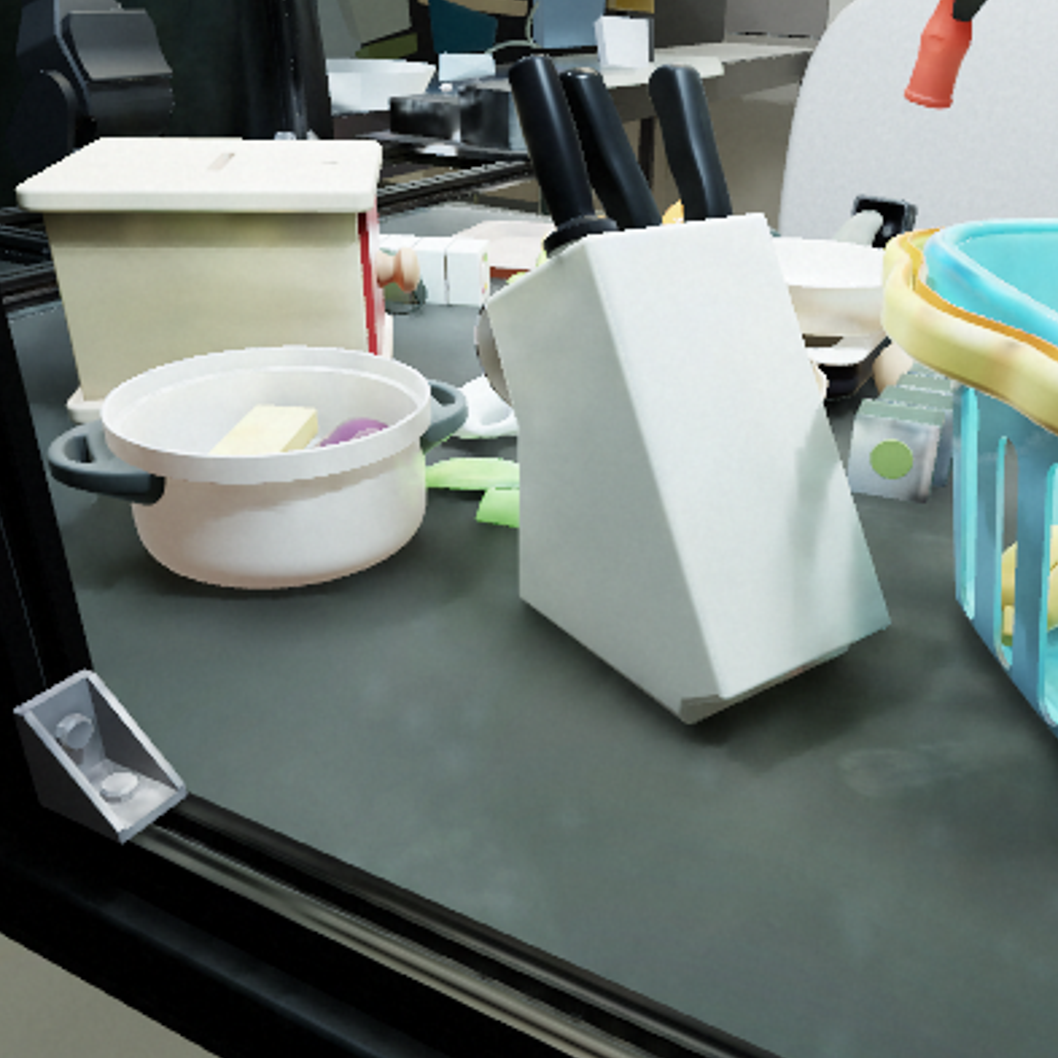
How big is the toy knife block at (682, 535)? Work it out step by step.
Actual size ≈ 13.7 cm
Edges: (590, 237), (734, 702)
Apparent size = √((734 − 590)² + (702 − 237)²) = 487 px
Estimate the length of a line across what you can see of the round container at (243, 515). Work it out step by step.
Actual size ≈ 12.6 cm
Edges: (49, 468), (425, 468)
Apparent size = 425 − 49 = 376 px
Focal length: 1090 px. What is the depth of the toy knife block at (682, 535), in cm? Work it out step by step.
Depth = focal length × actual size / apparent size = 1090 × 13.7 / 487 = 30.7 cm
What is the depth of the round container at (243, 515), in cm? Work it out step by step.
Depth = focal length × actual size / apparent size = 1090 × 12.6 / 376 = 36.5 cm
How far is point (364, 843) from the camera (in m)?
0.283
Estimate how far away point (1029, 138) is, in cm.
133.8
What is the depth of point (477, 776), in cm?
30.8
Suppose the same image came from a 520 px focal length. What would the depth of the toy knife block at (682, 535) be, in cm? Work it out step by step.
Depth = focal length × actual size / apparent size = 520 × 13.7 / 487 = 14.6 cm
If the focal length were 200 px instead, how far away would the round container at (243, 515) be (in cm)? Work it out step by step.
Depth = focal length × actual size / apparent size = 200 × 12.6 / 376 = 6.7 cm
